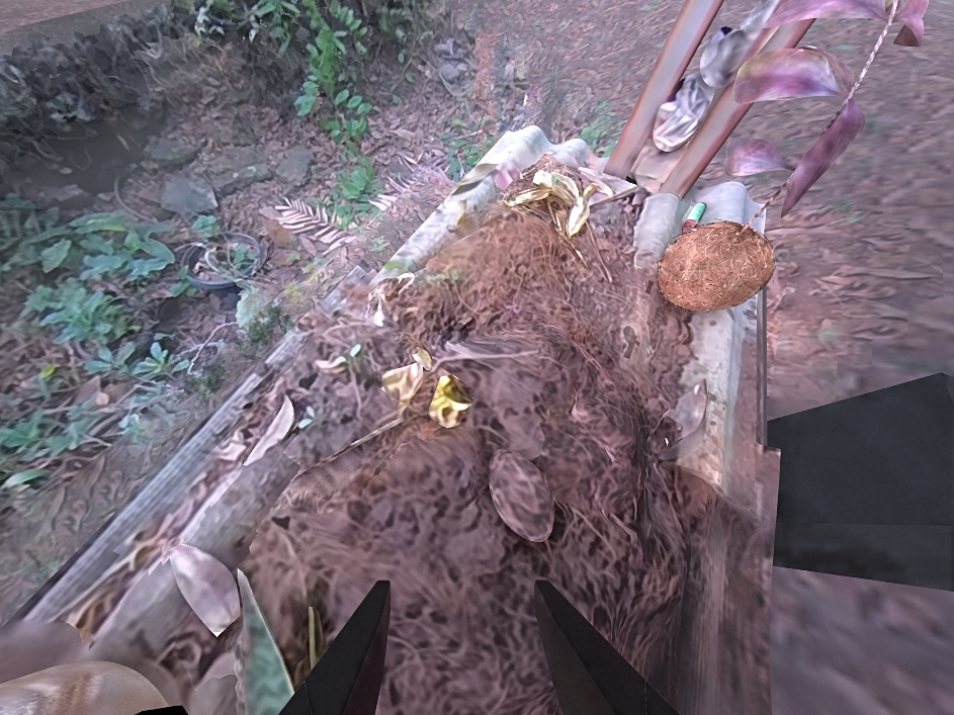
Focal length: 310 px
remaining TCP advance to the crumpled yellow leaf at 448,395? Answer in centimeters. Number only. 13.0
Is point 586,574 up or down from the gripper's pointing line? down
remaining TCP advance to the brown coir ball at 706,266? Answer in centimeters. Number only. 17.8
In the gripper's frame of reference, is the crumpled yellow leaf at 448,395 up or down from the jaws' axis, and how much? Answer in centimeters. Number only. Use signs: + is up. 3.1
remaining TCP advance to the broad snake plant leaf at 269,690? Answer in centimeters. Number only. 5.4
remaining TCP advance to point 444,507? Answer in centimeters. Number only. 7.2
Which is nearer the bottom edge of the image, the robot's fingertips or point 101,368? the robot's fingertips
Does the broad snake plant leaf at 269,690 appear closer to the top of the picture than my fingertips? no
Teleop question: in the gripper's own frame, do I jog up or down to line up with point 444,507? down
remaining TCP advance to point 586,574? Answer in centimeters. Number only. 5.6
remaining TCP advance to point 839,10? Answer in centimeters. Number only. 9.5
